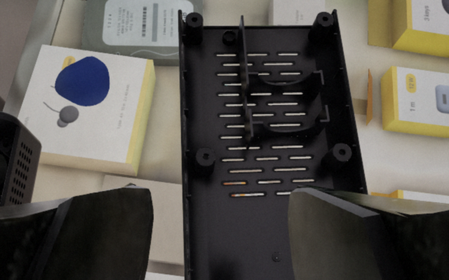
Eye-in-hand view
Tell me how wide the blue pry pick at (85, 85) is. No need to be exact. Approx. 3 cm
